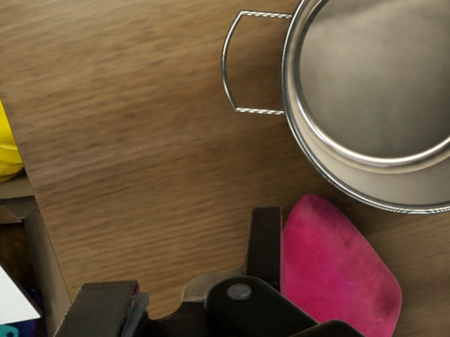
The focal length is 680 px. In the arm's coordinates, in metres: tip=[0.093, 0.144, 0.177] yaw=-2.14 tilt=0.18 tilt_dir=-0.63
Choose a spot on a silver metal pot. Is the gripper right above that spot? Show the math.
Silver metal pot: at (414, 120)
Spot straight below the gripper: (359, 145)
Offset right in the picture ≈ 0.024 m
Offset up in the picture ≈ 0.009 m
Picture right, in the arm's axes = (cos(yaw), sin(yaw)) = (cos(-2.14), sin(-2.14)) = (-0.539, -0.842)
Picture up, in the arm's axes = (-sin(yaw), cos(yaw)) = (0.842, -0.539)
Move = offset right × picture right + offset up × picture up = 0.024 × (-0.539, -0.842) + 0.009 × (0.842, -0.539) = (-0.005, -0.025) m
Target = tip + move = (0.093, 0.144) + (-0.005, -0.025) = (0.088, 0.119) m
Length of the move = √((-0.005)² + (-0.025)²) = 0.025 m
Lined up (within 0.02 m)? 0.025 ≥ 0.02, so no
